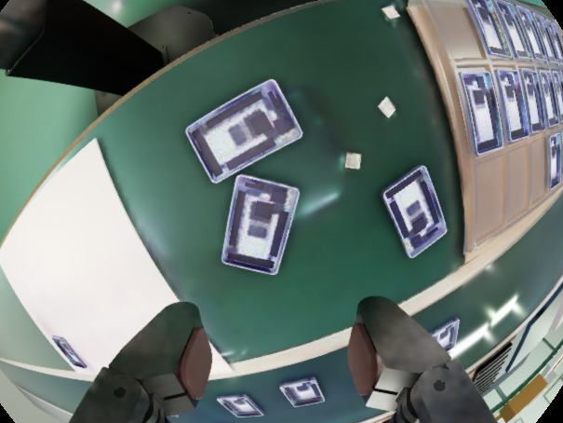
What's the range from the camera to the shallow rectangular casing at (246, 233), in centimeters? Roughly is fine.
Answer: 25
So how far is the spot at (186, 228) from the spot at (450, 327), in centimeters? Roughly is fine.
Answer: 48
How far does the shallow rectangular cover at (312, 393) sit from the tan tray at (489, 202), in centimeters? Roughly is fine.
Answer: 44
Tell me whether the spot at (284, 388) is closer to the camera than the tan tray at (489, 202). Reply YES or NO.
Answer: NO.
Is the black slatted tray at (481, 372) farther from the camera than the spot at (450, 327)? Reply YES or NO.
Answer: YES.
Is the distance from the camera to the spot at (208, 246) smaller than the distance from the camera to the shallow rectangular cover at (312, 393)? Reply YES or NO.
Answer: YES.
The spot at (521, 268) — depth, in centimeters? Roughly is fine.
Answer: 30
